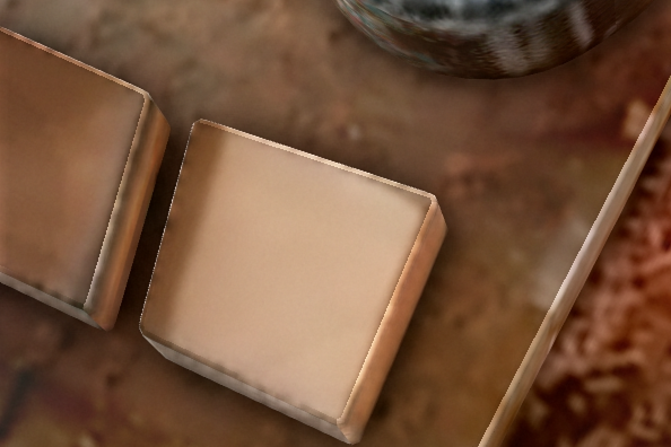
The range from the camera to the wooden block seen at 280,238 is 48.6 cm.
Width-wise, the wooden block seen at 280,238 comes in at 5.5 cm.
